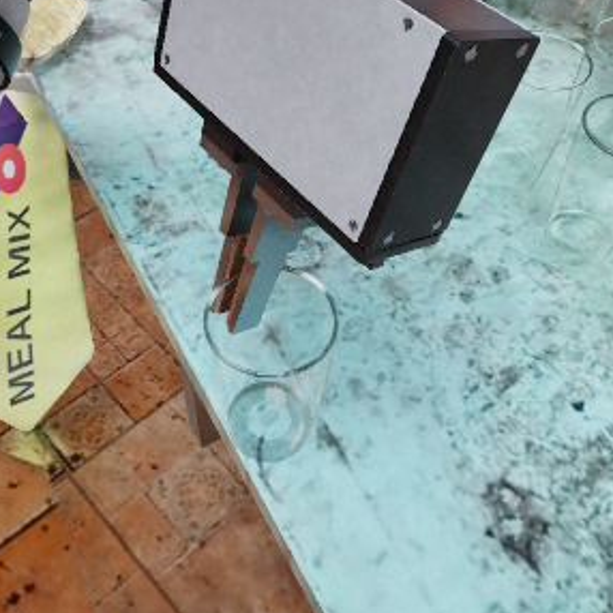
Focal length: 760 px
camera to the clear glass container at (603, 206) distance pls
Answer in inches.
18.4 inches.
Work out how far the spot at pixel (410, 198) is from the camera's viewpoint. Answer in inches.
9.9 inches.
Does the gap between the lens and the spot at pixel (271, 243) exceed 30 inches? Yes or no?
No.
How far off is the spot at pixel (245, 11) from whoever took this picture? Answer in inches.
10.7 inches.
